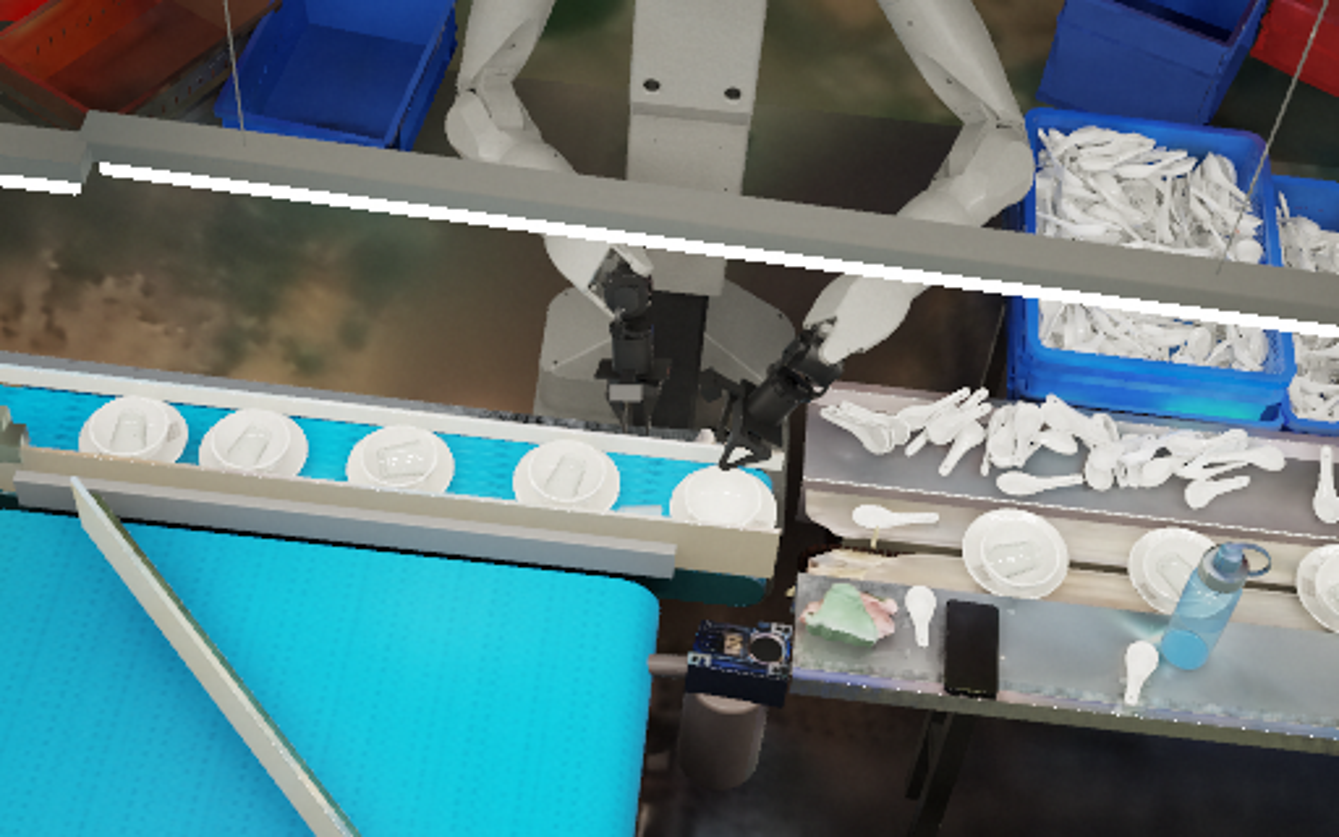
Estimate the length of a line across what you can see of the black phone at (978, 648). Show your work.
Real span ≈ 7.7 cm
Edges: (944, 648), (998, 648)
Apparent span = 998 − 944 = 54 px
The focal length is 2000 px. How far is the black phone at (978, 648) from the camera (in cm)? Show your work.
Depth = focal length × real span / apparent span = 2000 × 7.7 / 54 = 285.2 cm
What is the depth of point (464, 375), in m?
4.237
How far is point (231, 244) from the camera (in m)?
4.434
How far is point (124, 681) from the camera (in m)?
2.730
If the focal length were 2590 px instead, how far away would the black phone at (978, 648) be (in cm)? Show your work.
Depth = focal length × real span / apparent span = 2590 × 7.7 / 54 = 369.3 cm
